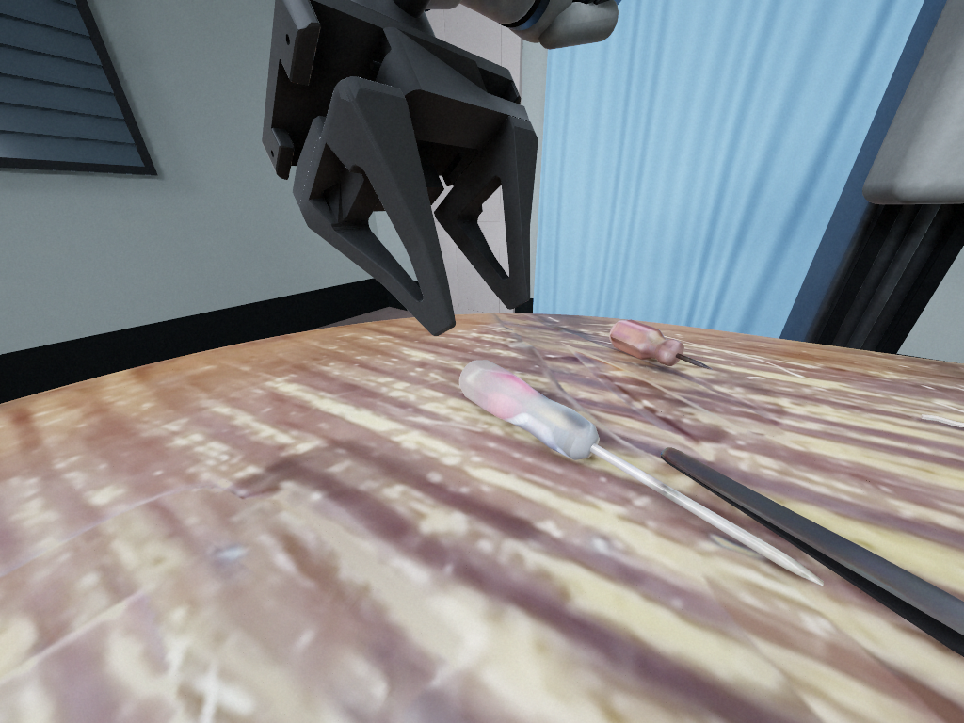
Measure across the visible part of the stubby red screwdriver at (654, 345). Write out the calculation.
Real size ≈ 6.2 cm
Endpoints: (611, 330), (704, 363)
Apparent size = √((704 − 611)² + (363 − 330)²) = 99 px
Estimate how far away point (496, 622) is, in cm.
8.1
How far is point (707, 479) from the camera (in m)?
0.12
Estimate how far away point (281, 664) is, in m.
0.07
